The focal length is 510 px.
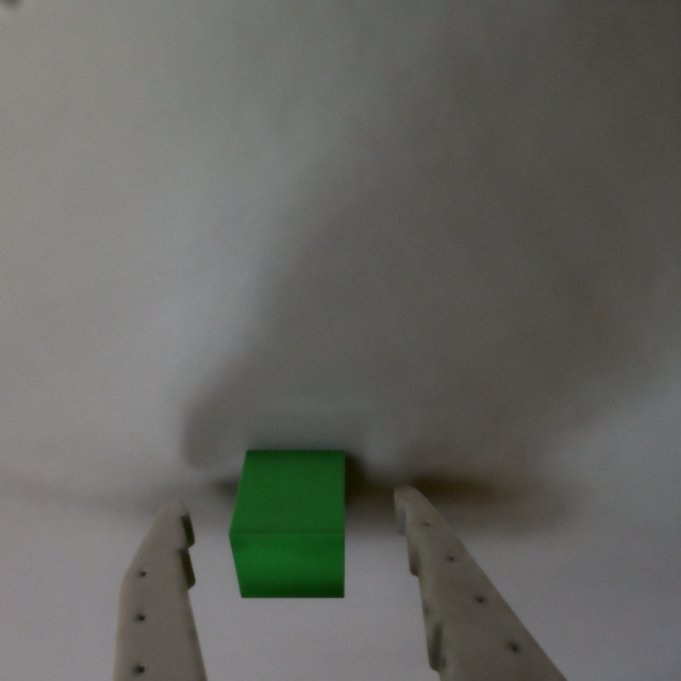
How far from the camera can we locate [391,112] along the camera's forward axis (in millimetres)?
86

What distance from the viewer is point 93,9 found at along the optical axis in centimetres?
7.8

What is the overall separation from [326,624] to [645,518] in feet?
0.36

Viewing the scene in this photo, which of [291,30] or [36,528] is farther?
[36,528]

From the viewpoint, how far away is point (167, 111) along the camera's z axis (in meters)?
0.09

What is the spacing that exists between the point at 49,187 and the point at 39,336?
0.04m

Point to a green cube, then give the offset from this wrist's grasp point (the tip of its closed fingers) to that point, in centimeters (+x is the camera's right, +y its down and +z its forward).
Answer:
[309, 488], offset (-0.5, -0.4, -0.9)

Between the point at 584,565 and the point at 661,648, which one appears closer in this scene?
the point at 584,565

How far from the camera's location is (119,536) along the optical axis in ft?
0.49

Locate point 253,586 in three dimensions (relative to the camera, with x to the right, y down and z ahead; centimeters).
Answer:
(-2.0, 5.8, 12.0)

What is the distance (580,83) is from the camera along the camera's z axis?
0.272 ft

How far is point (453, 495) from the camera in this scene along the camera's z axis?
0.14 m

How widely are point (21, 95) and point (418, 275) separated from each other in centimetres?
7.6

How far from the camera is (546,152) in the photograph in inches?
3.51

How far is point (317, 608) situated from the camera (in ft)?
0.56

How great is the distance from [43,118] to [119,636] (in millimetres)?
90

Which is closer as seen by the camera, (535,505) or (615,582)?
(535,505)

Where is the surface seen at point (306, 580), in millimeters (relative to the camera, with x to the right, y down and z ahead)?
(-8, 56, 118)
